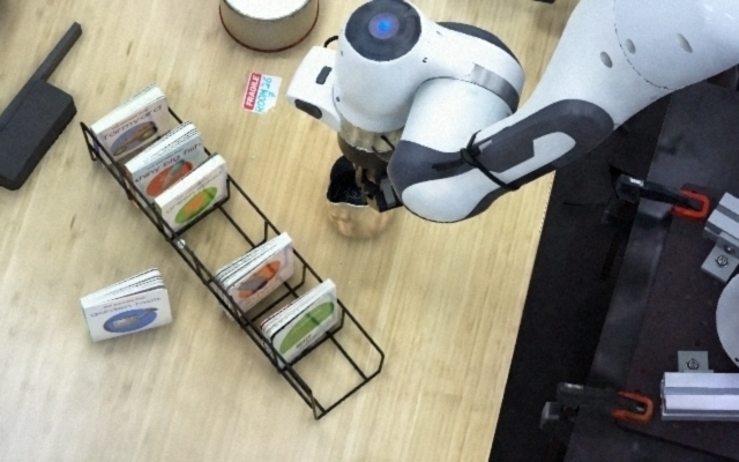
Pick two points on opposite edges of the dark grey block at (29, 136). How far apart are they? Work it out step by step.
Real size ≈ 5.7 cm
Endpoints: (8, 121), (49, 150)
Size in the image = √((49 − 8)² + (150 − 121)²) = 50 px
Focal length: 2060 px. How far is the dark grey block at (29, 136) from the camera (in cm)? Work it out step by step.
Depth = focal length × real size ÷ size in the image = 2060 × 5.7 ÷ 50 = 234.8 cm
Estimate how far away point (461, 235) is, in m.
2.31
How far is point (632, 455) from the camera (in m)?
2.27
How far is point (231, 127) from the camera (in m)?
2.36
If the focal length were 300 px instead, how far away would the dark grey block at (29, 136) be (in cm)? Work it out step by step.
Depth = focal length × real size ÷ size in the image = 300 × 5.7 ÷ 50 = 34.2 cm
